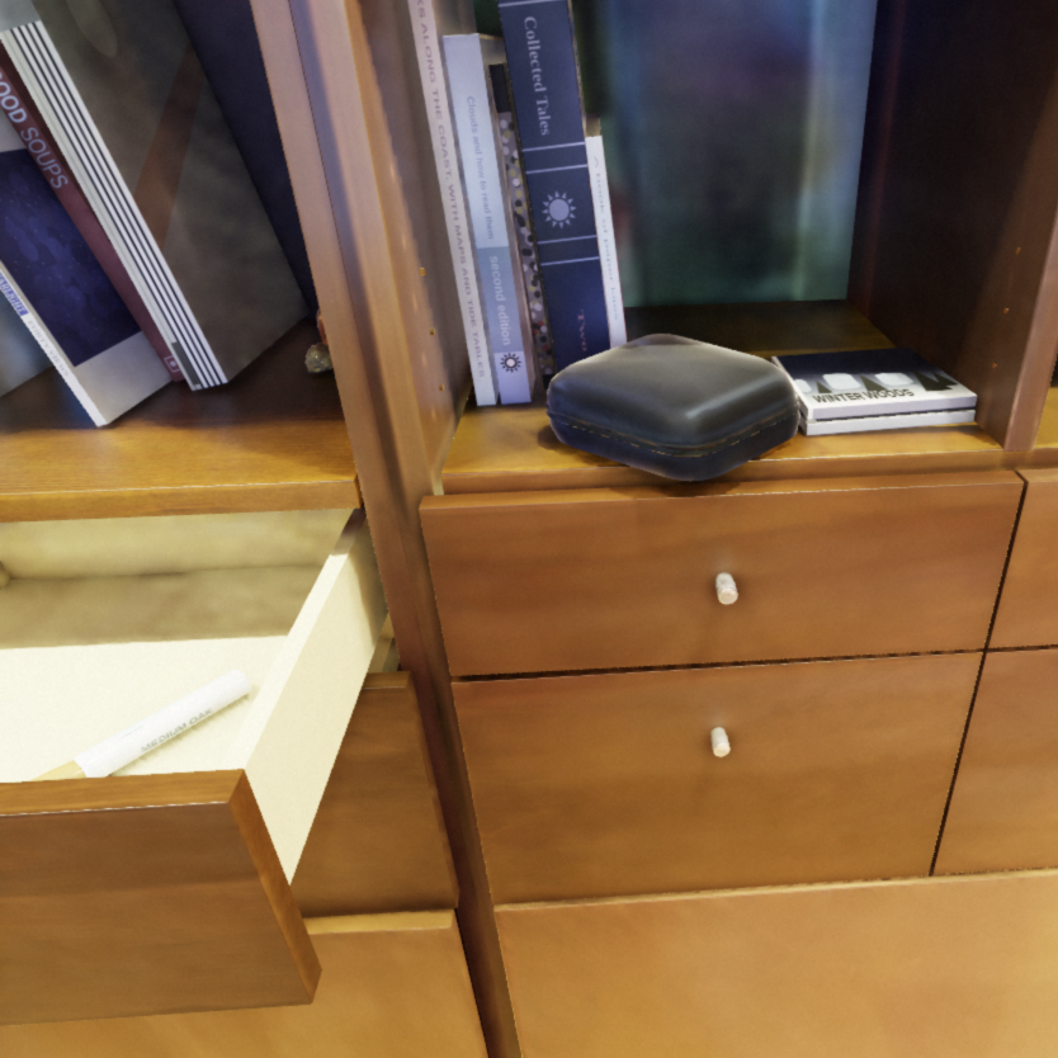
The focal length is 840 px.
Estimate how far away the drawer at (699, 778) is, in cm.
59.9
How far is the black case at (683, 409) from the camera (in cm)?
49.1
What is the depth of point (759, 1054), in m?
0.791
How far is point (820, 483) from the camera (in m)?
0.483
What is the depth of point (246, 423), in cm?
55.0
